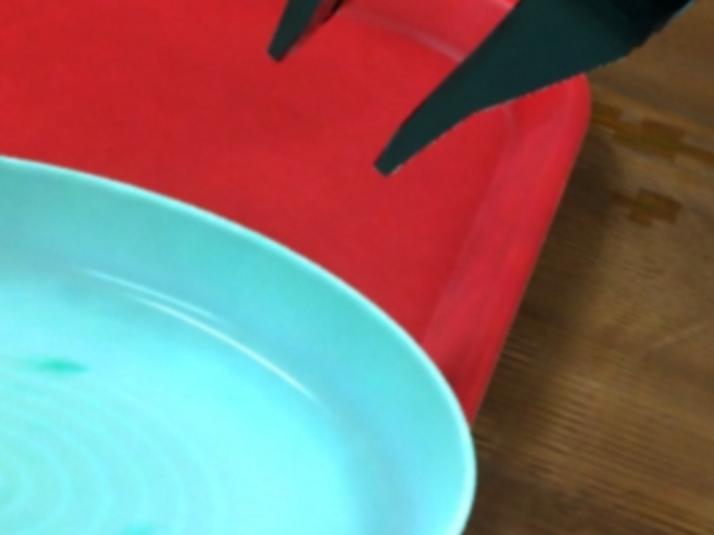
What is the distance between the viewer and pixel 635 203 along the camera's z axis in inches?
30.90

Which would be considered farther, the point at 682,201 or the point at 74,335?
the point at 682,201

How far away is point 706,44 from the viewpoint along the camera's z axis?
85.0 centimetres

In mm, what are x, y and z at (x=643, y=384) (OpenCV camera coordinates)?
(59, 24, 730)

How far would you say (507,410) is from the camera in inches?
28.01

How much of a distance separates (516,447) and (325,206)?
7.9cm

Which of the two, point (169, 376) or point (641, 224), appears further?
point (641, 224)

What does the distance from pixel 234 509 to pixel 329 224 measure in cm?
12.1

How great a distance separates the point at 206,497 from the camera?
64.1 centimetres

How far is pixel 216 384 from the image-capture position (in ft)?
2.226

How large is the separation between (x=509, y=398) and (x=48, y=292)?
0.312 ft

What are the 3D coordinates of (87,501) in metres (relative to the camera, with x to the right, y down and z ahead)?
(-0.048, 0.041, 0.632)

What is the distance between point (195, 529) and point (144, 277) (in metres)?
0.084

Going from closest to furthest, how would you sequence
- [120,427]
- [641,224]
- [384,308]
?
1. [120,427]
2. [384,308]
3. [641,224]

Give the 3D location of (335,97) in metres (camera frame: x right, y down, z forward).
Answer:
(-0.005, -0.038, 0.788)

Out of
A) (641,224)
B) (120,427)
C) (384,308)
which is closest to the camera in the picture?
(120,427)

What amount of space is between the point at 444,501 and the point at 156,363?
0.078 m

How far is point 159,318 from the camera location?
697 mm

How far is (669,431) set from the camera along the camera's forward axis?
71.8 cm

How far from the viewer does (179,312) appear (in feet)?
2.287

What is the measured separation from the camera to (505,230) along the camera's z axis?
738 millimetres

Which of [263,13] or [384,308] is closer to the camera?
[384,308]

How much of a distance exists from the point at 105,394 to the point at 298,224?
0.090 m
